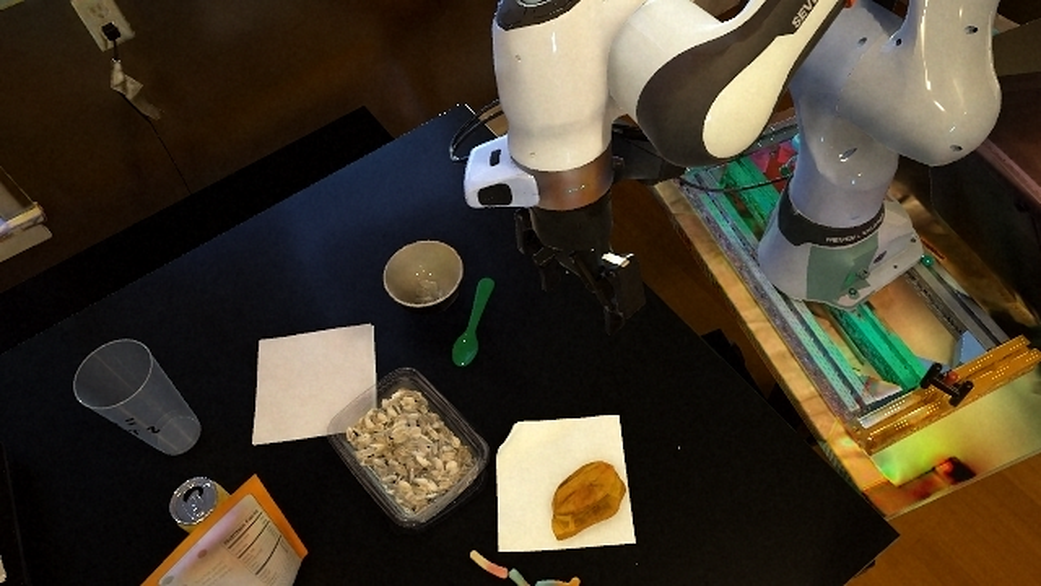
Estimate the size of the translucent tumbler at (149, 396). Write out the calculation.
Actual size ≈ 17.9 cm
Opposite edges: (86, 357), (201, 428)
Size in pixels = sqrt((201 - 86)^2 + (428 - 357)^2) = 135 px
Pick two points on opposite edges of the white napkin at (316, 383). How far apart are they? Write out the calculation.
Actual size ≈ 16.7 cm
Opposite edges: (257, 391), (375, 376)
Size in pixels = sqrt((375 - 257)^2 + (391 - 376)^2) = 119 px
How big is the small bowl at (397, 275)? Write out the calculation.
Actual size ≈ 11.1 cm
Opposite edges: (383, 278), (461, 278)
Size in pixels = 461 - 383 = 78 px
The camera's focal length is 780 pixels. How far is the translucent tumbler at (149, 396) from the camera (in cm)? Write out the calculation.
Depth = focal length * actual size / size in pixels = 780 * 17.9 / 135 = 103.4 cm
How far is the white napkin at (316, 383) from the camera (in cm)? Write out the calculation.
Depth = focal length * actual size / size in pixels = 780 * 16.7 / 119 = 109.5 cm
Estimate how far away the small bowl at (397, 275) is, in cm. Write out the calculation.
Depth = focal length * actual size / size in pixels = 780 * 11.1 / 78 = 111.0 cm
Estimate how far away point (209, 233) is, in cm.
166.0
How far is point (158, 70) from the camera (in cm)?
165.9
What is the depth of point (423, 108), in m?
2.166
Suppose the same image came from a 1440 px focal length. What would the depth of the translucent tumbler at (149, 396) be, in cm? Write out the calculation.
Depth = focal length * actual size / size in pixels = 1440 * 17.9 / 135 = 190.9 cm
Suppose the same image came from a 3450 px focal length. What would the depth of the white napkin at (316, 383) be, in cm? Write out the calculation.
Depth = focal length * actual size / size in pixels = 3450 * 16.7 / 119 = 484.2 cm
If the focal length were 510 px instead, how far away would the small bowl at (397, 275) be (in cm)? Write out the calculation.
Depth = focal length * actual size / size in pixels = 510 * 11.1 / 78 = 72.6 cm
